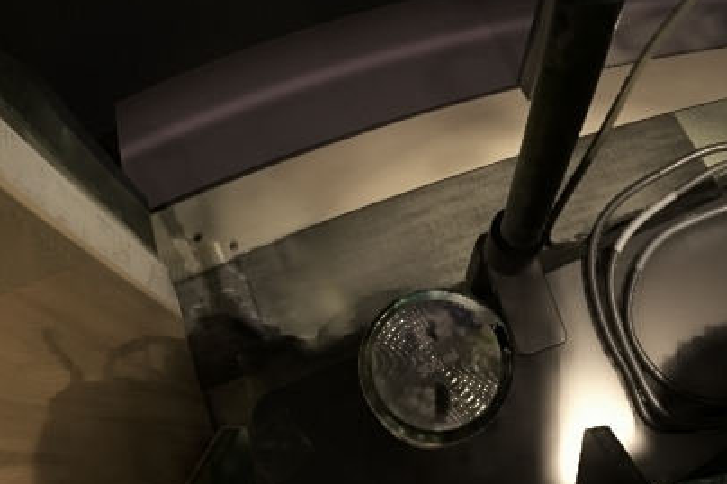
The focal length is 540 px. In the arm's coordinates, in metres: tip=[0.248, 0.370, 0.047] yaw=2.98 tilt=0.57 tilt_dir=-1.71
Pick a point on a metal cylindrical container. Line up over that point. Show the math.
Metal cylindrical container: pixel (420, 348)
Going straight down, the gripper lands at: (412, 439)
Gap right in the picture ≈ 0.003 m
Gap up in the picture ≈ 0.035 m
Picture right, in the arm's axes = (cos(yaw), sin(yaw)) = (cos(2.98), sin(2.98)) = (-0.987, 0.161)
Picture up, in the arm's axes = (-sin(yaw), cos(yaw)) = (-0.161, -0.987)
Move = gap right × picture right + gap up × picture up = 0.003 × (-0.987, 0.161) + 0.035 × (-0.161, -0.987) = (-0.009, -0.034) m
Goal = tip + move = (0.248, 0.370) + (-0.009, -0.034) = (0.239, 0.336) m
Distance to move = √((-0.009)² + (-0.034)²) = 0.035 m
Already lined up (within 0.02 m)? 0.035 ≥ 0.02, so no
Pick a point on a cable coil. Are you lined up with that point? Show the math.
Cable coil: pixel (632, 353)
Going straight down, the gripper lands at: (412, 439)
Gap right in the picture ≈ 0.115 m
Gap up in the picture ≈ 0.042 m
Picture right, in the arm's axes = (cos(yaw), sin(yaw)) = (cos(2.98), sin(2.98)) = (-0.987, 0.161)
Picture up, in the arm's axes = (-sin(yaw), cos(yaw)) = (-0.161, -0.987)
Move = gap right × picture right + gap up × picture up = 0.115 × (-0.987, 0.161) + 0.042 × (-0.161, -0.987) = (-0.120, -0.023) m
Goal = tip + move = (0.248, 0.370) + (-0.120, -0.023) = (0.128, 0.347) m
Distance to move = √((-0.120)² + (-0.023)²) = 0.122 m
Lined up (within 0.02 m)? 0.122 ≥ 0.02, so no
